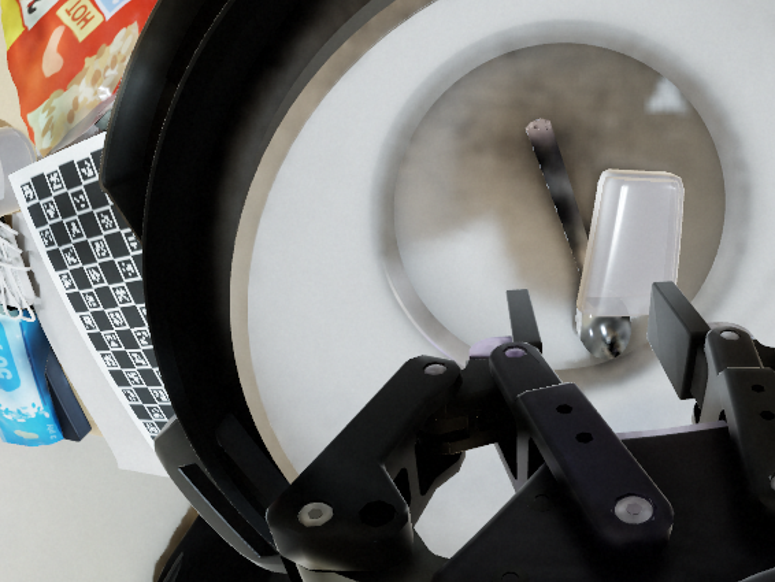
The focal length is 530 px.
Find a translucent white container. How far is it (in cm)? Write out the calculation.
Pixel: (642, 256)
Endpoints: (622, 316), (648, 171)
Size in pixels = sqrt((648 - 622)^2 + (316 - 171)^2) = 147 px
Real size: about 7.6 cm
Distance = focal length * real size / size in pixels = 530 * 7.6 / 147 = 27.4 cm
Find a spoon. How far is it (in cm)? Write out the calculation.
Pixel: (548, 144)
Endpoints: (536, 120), (584, 264)
Size in pixels = sqrt((584 - 536)^2 + (264 - 120)^2) = 152 px
Real size: about 8.0 cm
Distance = focal length * real size / size in pixels = 530 * 8.0 / 152 = 27.9 cm
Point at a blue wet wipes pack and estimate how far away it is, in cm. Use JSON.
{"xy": [8, 400], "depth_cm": 37.5}
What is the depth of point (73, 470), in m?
0.546
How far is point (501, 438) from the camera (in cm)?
11.8
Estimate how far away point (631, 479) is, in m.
0.070
